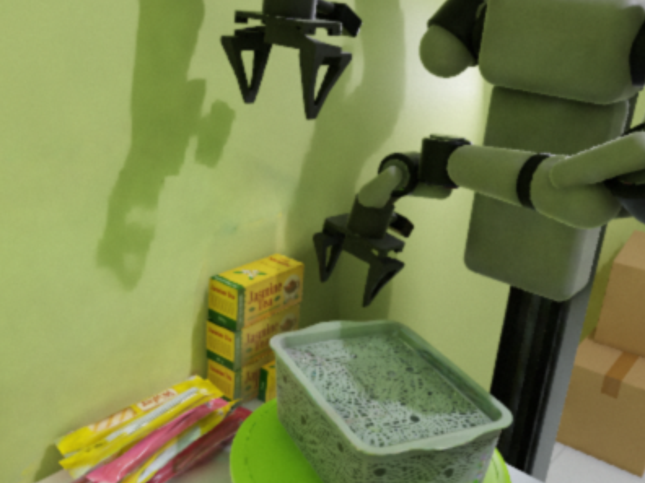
Input: Which of the cardboard carton @ 644,285 and the yellow wrapped wafer @ 179,444 is at the front, depth-wise?
Output: the yellow wrapped wafer
Input: please estimate depth for the tea box @ 220,335
Output: 101.2 centimeters
Input: What is the depth value of the point at 533,223?
Output: 103.4 centimeters
Input: Using depth, how far is the point at 634,384 from the tea box @ 220,335?
Output: 158.0 centimeters
Input: Determine whether the perforated plastic container @ 425,355 is located at a distance greater than 52 centimeters from the camera.
Output: yes
Input: Can you tell me whether the point at 603,356 or the point at 544,275 is closer to the camera?
Output: the point at 544,275
Input: Does the point at 580,87 sit beyond the 42 centimeters mark from the camera?
Output: yes
Input: How far back from the lens is the point at 440,477?
Output: 75.1 centimeters
